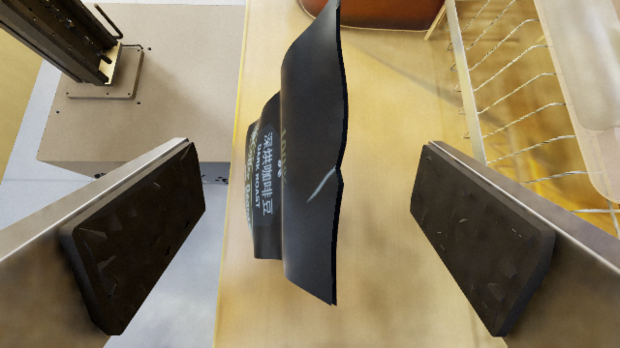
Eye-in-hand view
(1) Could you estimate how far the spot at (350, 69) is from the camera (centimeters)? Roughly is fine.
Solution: The spot at (350, 69) sits about 35 cm away.
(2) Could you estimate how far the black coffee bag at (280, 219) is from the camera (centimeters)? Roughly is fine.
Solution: The black coffee bag at (280, 219) sits about 16 cm away.
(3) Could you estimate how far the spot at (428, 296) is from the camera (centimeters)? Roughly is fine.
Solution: The spot at (428, 296) sits about 27 cm away.
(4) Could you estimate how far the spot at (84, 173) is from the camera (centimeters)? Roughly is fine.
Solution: The spot at (84, 173) sits about 81 cm away.
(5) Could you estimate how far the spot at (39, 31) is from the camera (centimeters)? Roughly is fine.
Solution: The spot at (39, 31) sits about 52 cm away.
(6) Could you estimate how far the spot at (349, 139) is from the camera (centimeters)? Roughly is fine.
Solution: The spot at (349, 139) sits about 32 cm away.
